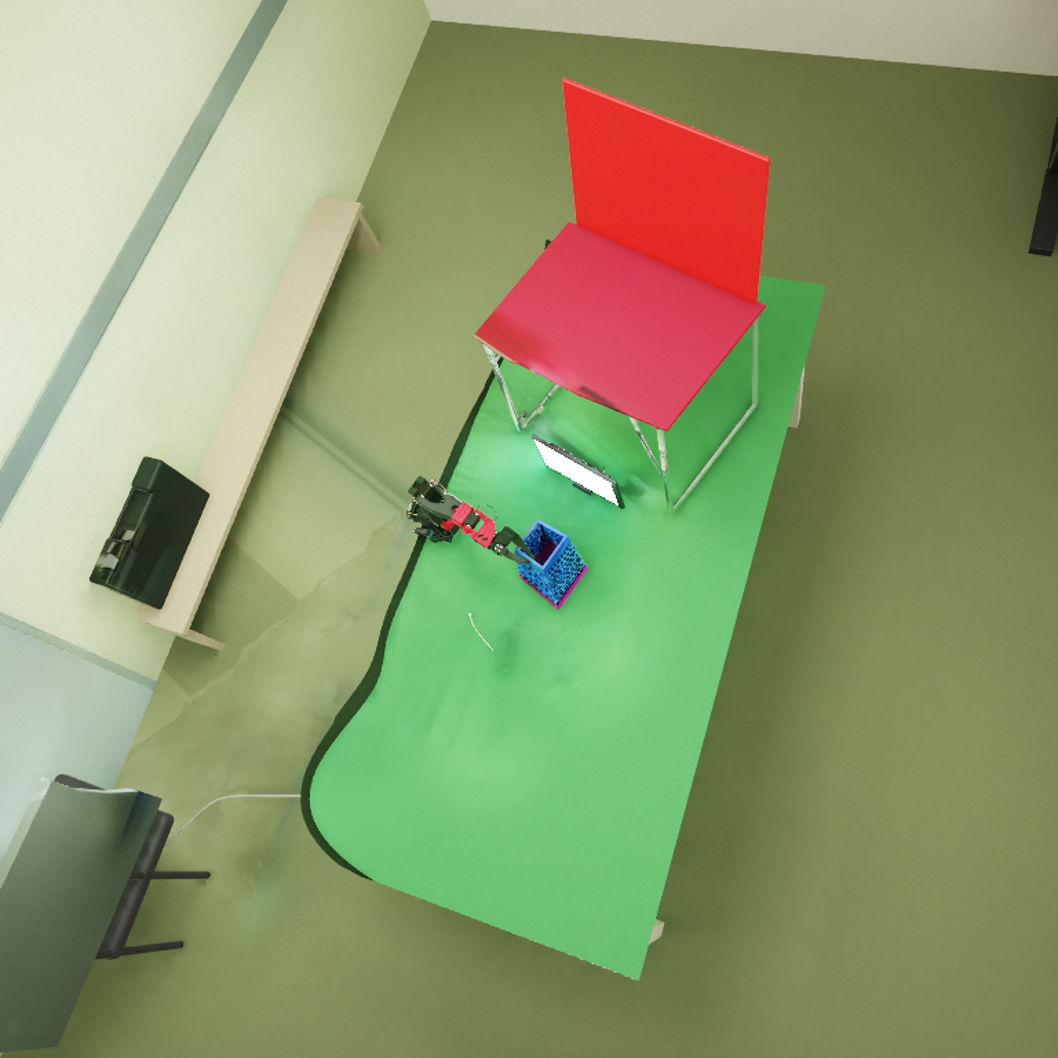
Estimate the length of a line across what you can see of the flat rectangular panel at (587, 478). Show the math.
True size ≈ 25.0 cm
Opposite edges: (537, 450), (622, 498)
Size in pixels = √((622 − 537)² + (498 − 450)²) = 98 px
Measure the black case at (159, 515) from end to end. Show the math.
True size ≈ 41.7 cm
Opposite edges: (124, 596), (179, 472)
Size in pixels = √((179 − 124)² + (596 − 472)²) = 136 px
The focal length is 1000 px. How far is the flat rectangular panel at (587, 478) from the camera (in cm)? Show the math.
Depth = focal length × true size ÷ size in pixels = 1000 × 25.0 ÷ 98 = 255.1 cm
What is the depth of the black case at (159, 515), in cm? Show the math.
Depth = focal length × true size ÷ size in pixels = 1000 × 41.7 ÷ 136 = 306.6 cm
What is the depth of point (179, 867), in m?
3.250
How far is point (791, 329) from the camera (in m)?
2.581
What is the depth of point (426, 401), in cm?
361.1
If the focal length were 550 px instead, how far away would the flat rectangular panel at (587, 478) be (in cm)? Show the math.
Depth = focal length × true size ÷ size in pixels = 550 × 25.0 ÷ 98 = 140.3 cm
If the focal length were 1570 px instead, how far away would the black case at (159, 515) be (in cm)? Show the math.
Depth = focal length × true size ÷ size in pixels = 1570 × 41.7 ÷ 136 = 481.4 cm
